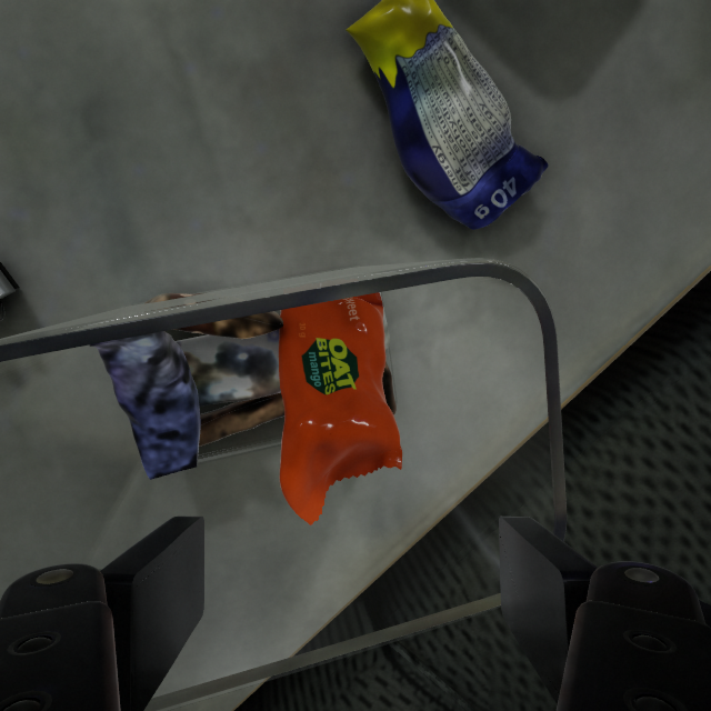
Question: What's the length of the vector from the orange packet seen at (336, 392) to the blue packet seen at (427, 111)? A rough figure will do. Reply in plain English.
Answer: roughly 14 centimeters

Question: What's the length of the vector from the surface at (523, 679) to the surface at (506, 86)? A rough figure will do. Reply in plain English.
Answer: roughly 47 centimeters

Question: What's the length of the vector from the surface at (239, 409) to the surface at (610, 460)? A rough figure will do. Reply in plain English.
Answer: roughly 30 centimeters

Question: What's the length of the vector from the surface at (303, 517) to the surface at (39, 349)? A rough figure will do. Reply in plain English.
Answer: roughly 12 centimeters

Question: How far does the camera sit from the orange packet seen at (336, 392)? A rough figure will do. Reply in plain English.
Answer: Depth: 21 centimeters.

